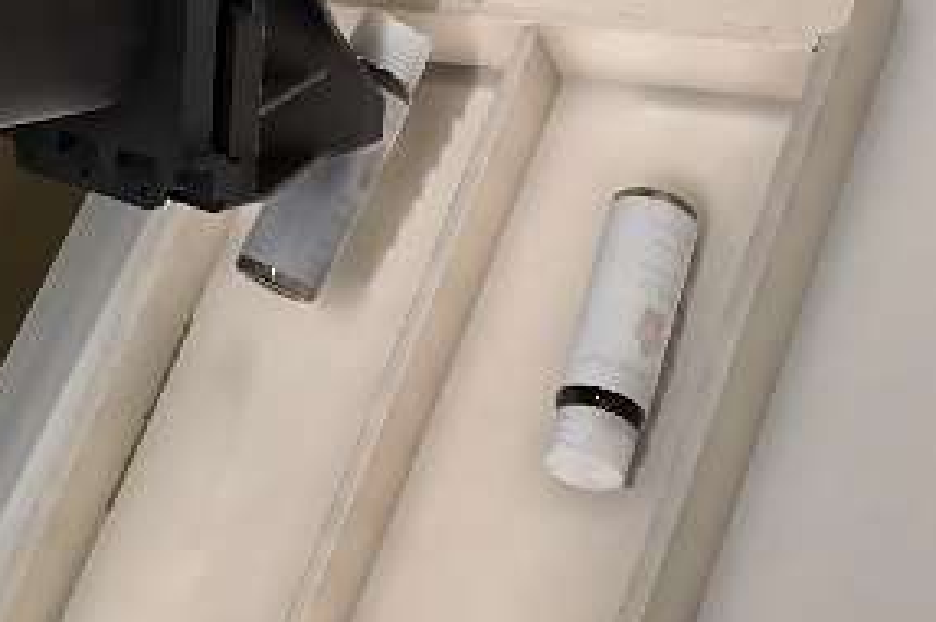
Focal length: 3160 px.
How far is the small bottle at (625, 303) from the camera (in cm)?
79.9
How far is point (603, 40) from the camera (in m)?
0.862
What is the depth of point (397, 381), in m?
0.822
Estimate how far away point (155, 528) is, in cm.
85.7
